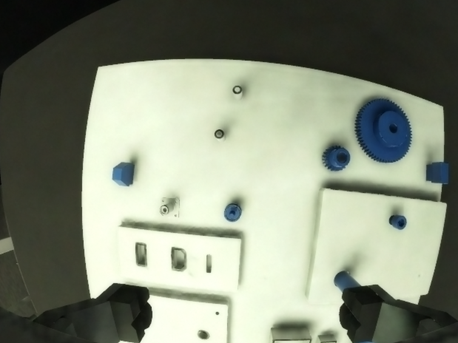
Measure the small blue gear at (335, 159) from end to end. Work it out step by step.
Real span ≈ 2.2 cm
Edges: (335, 145), (335, 171)
Span in the image = 171 − 145 = 26 px
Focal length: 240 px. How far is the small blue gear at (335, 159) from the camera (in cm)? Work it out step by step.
Distance from the camera = focal length × real span / span in the image = 240 × 2.2 / 26 = 20.3 cm
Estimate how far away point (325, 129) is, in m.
0.204
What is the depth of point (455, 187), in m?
0.225
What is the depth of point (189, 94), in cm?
19.5
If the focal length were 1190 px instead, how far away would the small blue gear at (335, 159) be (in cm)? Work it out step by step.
Distance from the camera = focal length × real span / span in the image = 1190 × 2.2 / 26 = 100.7 cm
